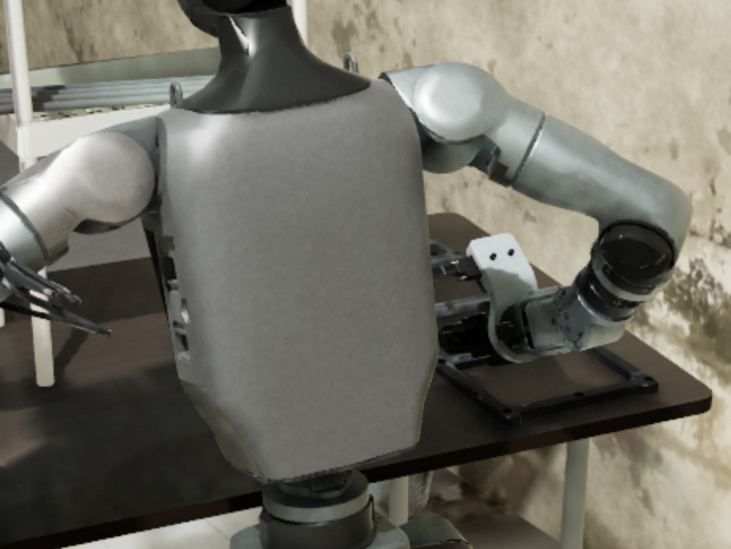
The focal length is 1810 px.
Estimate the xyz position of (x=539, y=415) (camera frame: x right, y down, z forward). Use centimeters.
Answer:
(16.6, 13.5, 172.9)

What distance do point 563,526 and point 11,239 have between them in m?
0.82

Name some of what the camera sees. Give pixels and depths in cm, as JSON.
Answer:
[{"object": "grey rod", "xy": [48, 106], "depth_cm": 172.0}]

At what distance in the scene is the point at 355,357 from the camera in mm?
1374

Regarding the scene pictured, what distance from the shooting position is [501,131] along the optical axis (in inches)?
56.00

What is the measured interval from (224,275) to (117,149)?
0.393 feet

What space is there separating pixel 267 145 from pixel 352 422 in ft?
0.73

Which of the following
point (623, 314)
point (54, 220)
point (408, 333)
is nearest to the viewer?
point (54, 220)

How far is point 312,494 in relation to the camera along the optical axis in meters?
1.41

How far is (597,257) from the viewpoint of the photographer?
1498 mm

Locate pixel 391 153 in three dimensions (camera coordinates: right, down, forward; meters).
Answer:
(0.020, -0.091, 1.370)

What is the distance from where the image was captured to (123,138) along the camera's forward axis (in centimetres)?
132.5

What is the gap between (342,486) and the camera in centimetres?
141.7

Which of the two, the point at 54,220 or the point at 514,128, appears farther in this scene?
the point at 514,128

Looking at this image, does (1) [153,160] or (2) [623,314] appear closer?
(1) [153,160]

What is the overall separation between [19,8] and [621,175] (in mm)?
579

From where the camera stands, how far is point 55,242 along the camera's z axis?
1307mm

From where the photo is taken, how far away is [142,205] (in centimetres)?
132.7
